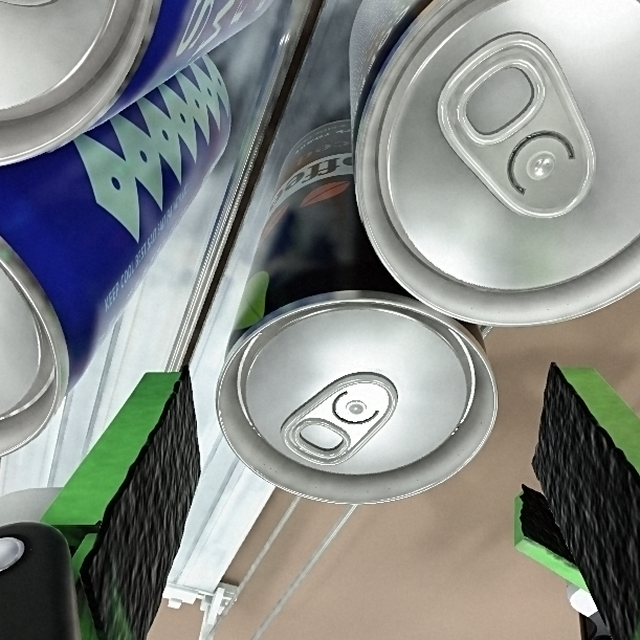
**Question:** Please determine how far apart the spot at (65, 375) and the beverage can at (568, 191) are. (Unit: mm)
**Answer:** That's roughly 76 millimeters.

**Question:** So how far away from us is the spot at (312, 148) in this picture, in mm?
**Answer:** That's 159 millimeters.

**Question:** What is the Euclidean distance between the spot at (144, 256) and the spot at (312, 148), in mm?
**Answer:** Roughly 75 millimeters.

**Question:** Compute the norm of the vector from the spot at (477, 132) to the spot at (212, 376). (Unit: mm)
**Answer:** Close to 200 millimeters.

